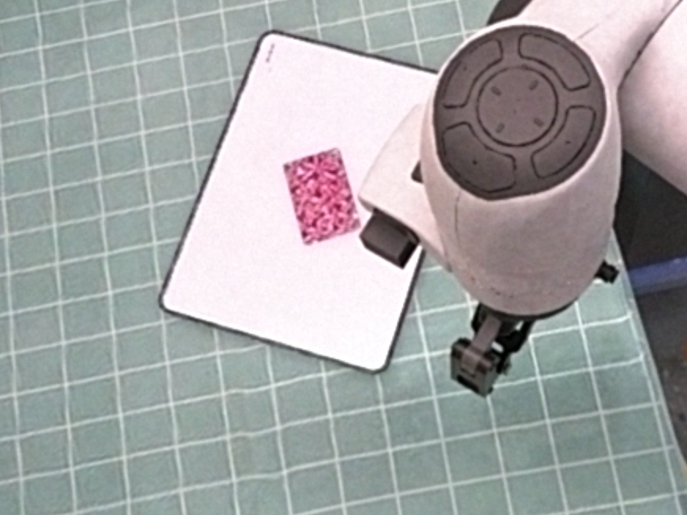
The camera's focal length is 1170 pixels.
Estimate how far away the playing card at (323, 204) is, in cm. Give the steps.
Real size ≈ 8.6 cm
Edges: (309, 155), (333, 237)
Size in the image = √((333 - 309)² + (237 - 155)²) = 85 px
Depth = focal length · real size / size in the image = 1170 · 8.6 / 85 = 118.4 cm
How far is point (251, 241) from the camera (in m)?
1.11
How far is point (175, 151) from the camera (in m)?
1.15
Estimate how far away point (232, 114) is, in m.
1.15
